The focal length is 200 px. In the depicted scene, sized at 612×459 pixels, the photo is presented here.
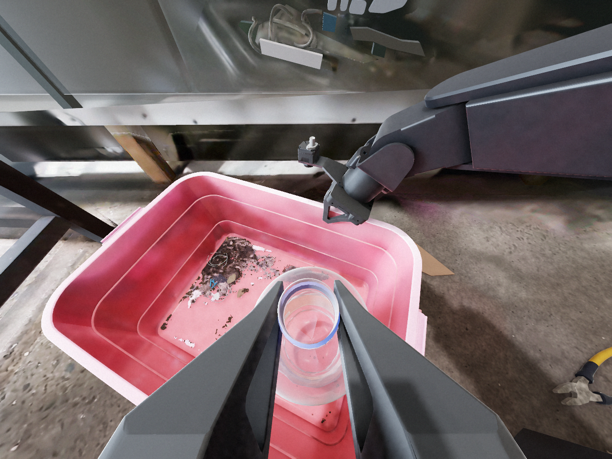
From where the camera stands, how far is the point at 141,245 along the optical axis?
37.4 cm

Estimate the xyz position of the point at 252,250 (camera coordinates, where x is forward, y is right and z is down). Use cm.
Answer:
(54.7, -14.9, 5.9)

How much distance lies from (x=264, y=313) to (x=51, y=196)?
0.684m

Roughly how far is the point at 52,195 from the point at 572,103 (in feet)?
2.643

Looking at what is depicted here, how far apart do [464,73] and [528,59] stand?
51mm

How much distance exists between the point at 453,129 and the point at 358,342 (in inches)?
8.35

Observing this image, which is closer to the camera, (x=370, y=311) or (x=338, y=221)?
(x=338, y=221)

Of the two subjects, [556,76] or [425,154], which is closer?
[556,76]

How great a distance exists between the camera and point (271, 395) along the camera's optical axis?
80mm

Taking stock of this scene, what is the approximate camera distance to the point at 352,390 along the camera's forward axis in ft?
0.261

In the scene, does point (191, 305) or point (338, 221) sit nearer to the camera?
point (338, 221)

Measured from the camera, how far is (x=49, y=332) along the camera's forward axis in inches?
10.04

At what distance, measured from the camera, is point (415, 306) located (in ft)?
0.856

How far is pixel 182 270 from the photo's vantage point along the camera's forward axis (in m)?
0.472

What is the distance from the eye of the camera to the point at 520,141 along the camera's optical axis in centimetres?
14.5

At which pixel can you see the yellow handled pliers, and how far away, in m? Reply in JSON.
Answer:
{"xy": [589, 369], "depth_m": 0.377}

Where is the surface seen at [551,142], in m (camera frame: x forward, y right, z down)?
(0.132, 0.165, -0.058)

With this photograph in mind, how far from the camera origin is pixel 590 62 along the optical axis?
0.345 ft
